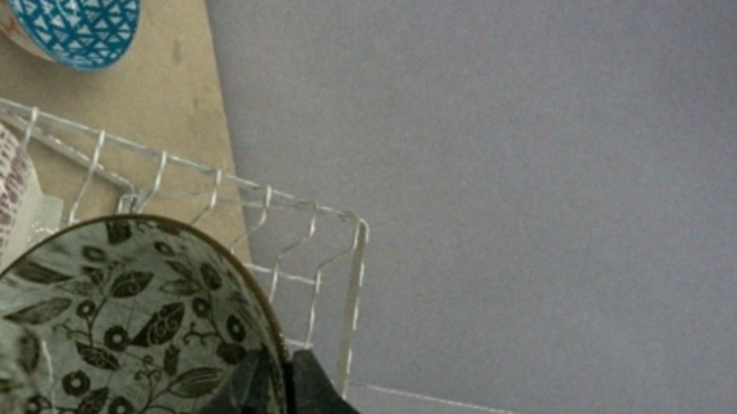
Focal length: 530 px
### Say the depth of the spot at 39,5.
33.0 centimeters.

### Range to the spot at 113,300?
17.9 centimeters.

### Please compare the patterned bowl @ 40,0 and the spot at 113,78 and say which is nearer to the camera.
The patterned bowl @ 40,0.

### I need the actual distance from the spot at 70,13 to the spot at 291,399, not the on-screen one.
34.7 centimeters.

